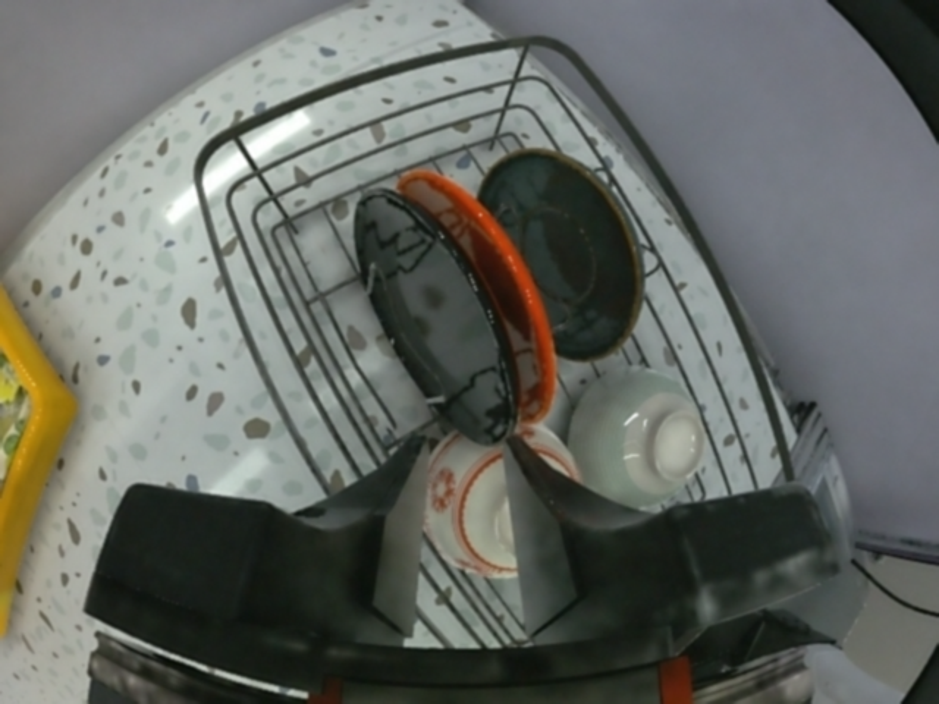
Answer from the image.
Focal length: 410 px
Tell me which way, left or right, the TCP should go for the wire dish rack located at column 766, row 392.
Right.
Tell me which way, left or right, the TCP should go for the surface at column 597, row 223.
Right.
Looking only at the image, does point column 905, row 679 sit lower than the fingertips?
Yes.
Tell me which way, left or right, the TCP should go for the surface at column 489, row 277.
Right.
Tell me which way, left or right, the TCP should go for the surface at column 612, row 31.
Right.
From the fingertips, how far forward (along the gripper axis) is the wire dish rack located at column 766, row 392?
5.6 centimetres.
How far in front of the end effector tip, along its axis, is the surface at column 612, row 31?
35.0 centimetres.
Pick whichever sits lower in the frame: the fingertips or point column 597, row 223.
The fingertips.
